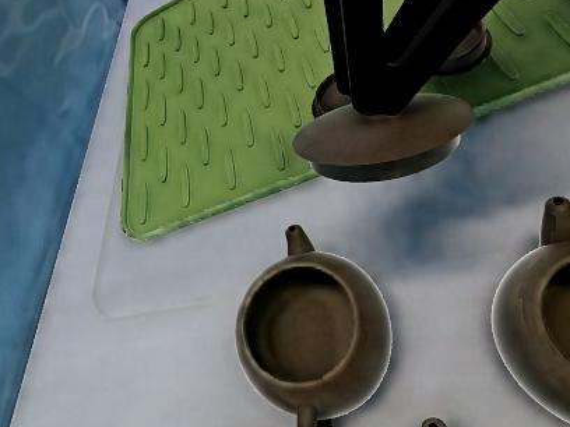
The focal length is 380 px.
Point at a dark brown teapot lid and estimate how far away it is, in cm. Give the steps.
Pixel: (348, 156)
Edges: (296, 152), (467, 127)
Span in pixels = √((467 - 296)² + (152 - 127)²) = 173 px
True span ≈ 5.1 cm
Depth = focal length × true span / span in pixels = 380 × 5.1 / 173 = 11.2 cm
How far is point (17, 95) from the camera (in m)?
0.33
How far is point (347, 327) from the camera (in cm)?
20.7
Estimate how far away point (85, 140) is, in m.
0.40
